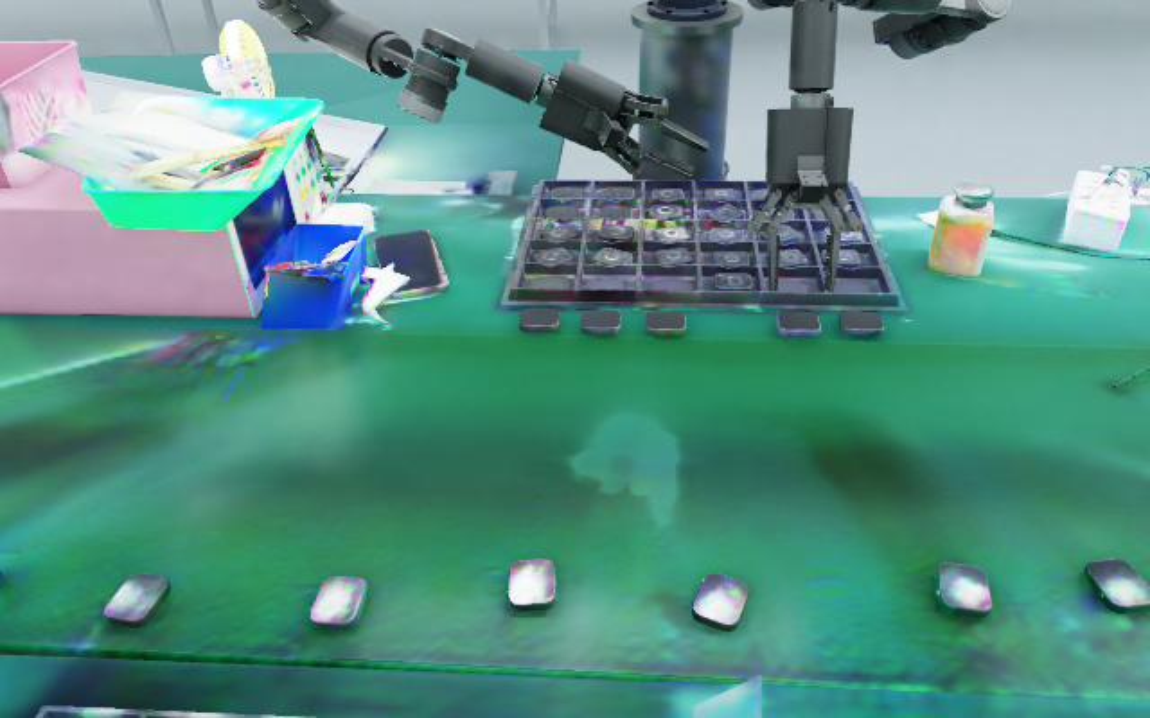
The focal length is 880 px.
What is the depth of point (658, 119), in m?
1.093
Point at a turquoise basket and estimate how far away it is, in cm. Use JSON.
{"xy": [151, 216], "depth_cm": 95.4}
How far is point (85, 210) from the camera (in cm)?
102.1
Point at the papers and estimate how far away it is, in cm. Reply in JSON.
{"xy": [164, 131], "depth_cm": 109.1}
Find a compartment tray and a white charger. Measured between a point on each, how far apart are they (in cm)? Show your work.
Compartment tray: pixel (550, 282), depth ≈ 113.5 cm
White charger: pixel (1107, 203), depth ≈ 115.1 cm
Offset across the image ≈ 73.4 cm
Depth offset = 115.1 - 113.5 = 1.6 cm
Total distance = √(offset across the image² + depth offset²) = √(73.4² + 1.6²) = 73.4 cm
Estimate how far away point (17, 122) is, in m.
1.048
